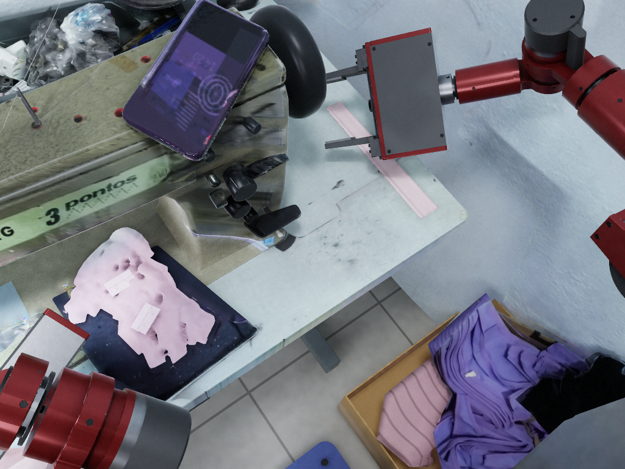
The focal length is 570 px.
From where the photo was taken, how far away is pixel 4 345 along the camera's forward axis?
647 millimetres

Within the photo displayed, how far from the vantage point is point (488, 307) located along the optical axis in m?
1.160

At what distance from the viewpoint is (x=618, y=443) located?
0.728 ft

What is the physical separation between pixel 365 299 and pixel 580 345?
55.6 cm

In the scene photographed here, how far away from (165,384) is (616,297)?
785mm

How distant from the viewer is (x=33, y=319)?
0.665 metres

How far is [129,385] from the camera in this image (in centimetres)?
63.8

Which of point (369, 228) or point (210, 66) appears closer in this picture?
point (210, 66)

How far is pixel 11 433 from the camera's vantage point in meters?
0.331

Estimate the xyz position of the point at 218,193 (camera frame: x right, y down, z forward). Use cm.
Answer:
(-9.6, -4.1, 57.6)

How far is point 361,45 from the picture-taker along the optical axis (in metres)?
1.107

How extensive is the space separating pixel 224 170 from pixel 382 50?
0.891 feet

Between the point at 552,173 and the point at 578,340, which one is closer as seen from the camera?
the point at 552,173

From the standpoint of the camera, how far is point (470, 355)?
1.138 metres

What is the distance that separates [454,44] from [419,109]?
285 mm

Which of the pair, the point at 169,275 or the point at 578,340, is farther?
the point at 578,340

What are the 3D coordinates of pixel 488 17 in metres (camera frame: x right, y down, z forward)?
(0.262, -0.322, 0.840)
